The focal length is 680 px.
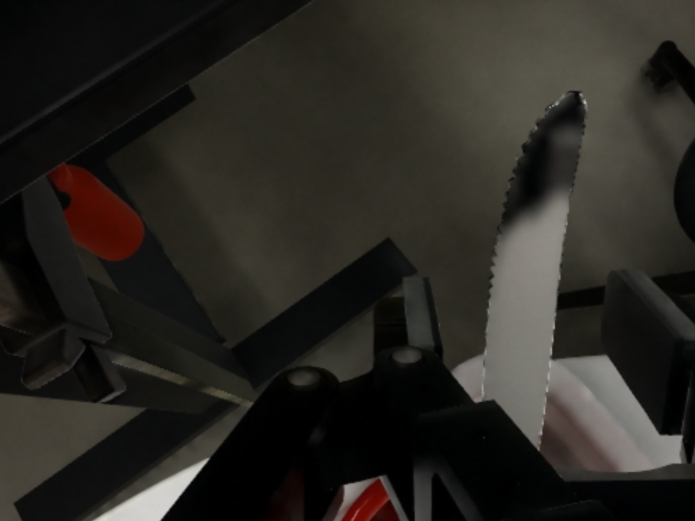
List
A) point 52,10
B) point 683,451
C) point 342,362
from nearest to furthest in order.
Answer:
point 683,451, point 52,10, point 342,362

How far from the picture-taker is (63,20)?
15.6 cm

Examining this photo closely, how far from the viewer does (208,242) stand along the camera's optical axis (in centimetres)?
107.2

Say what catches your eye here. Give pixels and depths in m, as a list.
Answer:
- knife (509, 370): 0.175 m

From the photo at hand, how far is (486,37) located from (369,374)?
1.097 metres

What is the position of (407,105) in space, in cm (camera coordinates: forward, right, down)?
(110.7, 9.6, -25.1)

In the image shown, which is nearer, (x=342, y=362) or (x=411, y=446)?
(x=411, y=446)

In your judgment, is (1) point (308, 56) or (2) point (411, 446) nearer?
(2) point (411, 446)

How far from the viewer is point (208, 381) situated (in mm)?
336

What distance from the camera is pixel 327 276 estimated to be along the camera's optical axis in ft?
3.433

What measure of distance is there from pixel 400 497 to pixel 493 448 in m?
0.034

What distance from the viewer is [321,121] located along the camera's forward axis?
43.73 inches

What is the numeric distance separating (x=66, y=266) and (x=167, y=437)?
73.8cm

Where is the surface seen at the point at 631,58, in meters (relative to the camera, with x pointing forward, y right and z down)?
(1.102, 0.458, -0.327)

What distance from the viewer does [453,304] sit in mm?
1023

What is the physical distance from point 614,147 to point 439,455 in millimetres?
1076

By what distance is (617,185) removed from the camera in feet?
3.449

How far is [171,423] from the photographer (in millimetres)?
899
